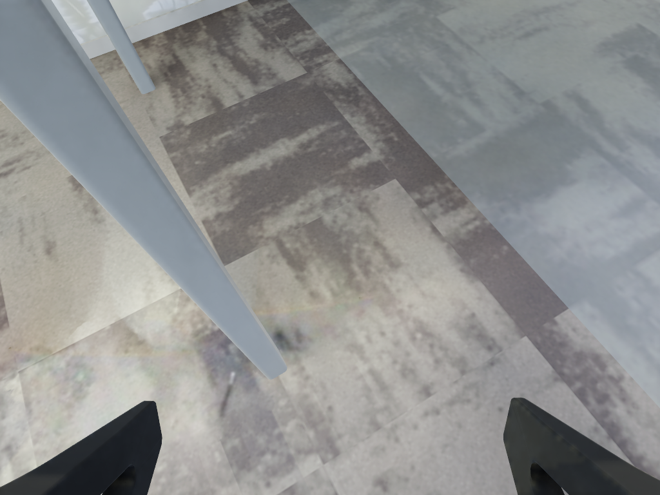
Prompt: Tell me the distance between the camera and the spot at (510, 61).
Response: around 52.7 inches

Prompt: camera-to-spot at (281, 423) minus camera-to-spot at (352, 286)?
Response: around -5.3 inches

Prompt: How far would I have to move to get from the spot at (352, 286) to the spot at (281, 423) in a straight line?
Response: around 13.1 inches

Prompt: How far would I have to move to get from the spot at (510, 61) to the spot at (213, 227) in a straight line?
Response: around 40.7 inches

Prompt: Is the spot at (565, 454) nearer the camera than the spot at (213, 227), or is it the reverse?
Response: the spot at (565, 454)

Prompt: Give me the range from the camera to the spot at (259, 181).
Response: around 46.3 inches

